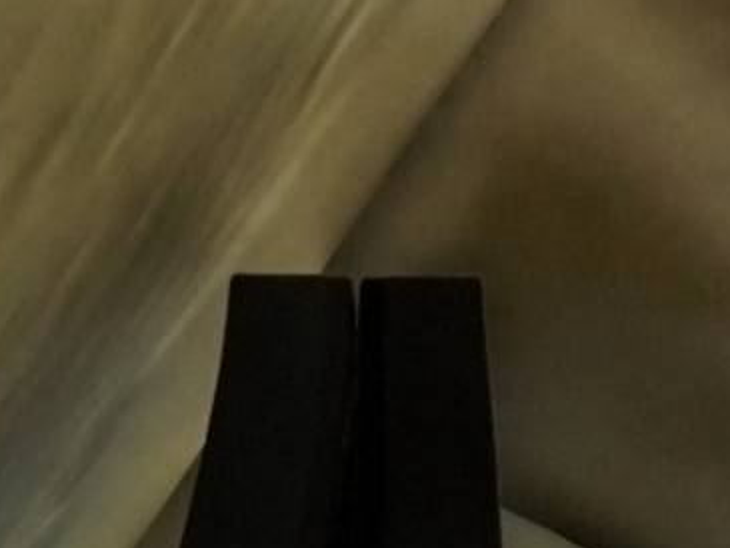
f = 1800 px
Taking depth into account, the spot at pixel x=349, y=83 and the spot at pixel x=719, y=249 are three centimetres apart.
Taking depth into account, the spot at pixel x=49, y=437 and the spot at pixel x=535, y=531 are four centimetres apart.
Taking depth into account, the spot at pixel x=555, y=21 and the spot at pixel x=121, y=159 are five centimetres apart.
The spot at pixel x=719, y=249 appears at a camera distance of twelve centimetres.
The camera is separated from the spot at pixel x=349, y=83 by ten centimetres.
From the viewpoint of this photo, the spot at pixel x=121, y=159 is seven centimetres away.
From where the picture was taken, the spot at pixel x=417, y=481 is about eight centimetres away.
